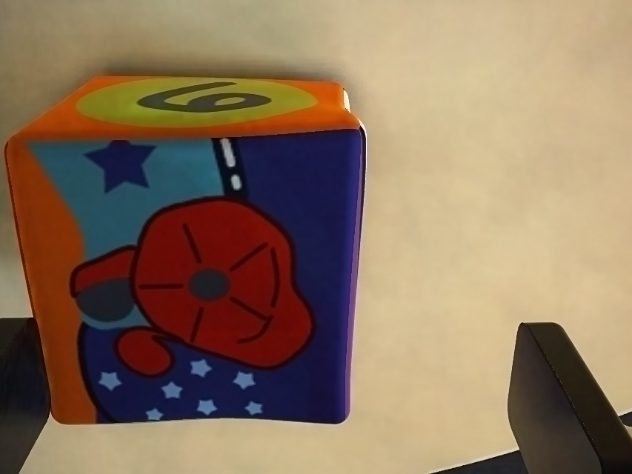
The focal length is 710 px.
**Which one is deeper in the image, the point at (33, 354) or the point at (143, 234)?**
the point at (143, 234)

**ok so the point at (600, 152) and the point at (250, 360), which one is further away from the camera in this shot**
the point at (600, 152)

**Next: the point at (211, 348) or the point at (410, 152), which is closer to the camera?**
the point at (211, 348)

